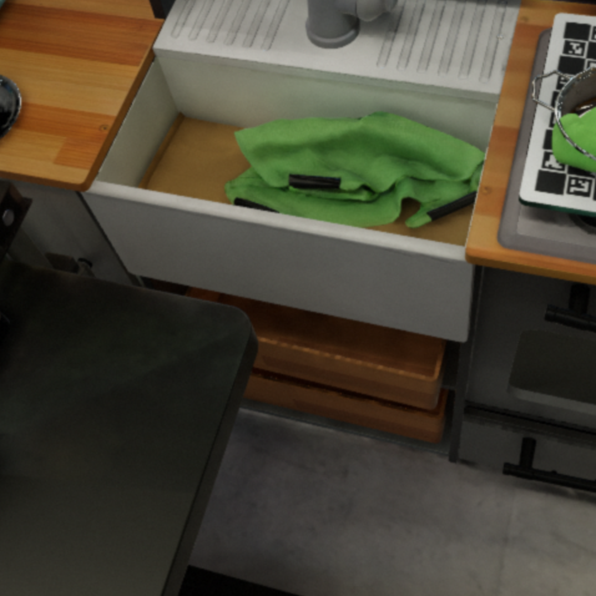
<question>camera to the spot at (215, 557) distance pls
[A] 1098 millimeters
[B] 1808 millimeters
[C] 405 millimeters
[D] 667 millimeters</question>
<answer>A</answer>
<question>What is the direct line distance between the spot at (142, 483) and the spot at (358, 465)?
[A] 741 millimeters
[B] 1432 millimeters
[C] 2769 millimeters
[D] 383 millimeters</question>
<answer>A</answer>
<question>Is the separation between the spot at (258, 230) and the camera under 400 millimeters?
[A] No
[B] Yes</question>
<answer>A</answer>
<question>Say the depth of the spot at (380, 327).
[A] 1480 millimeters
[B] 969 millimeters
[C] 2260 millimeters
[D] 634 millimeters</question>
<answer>B</answer>
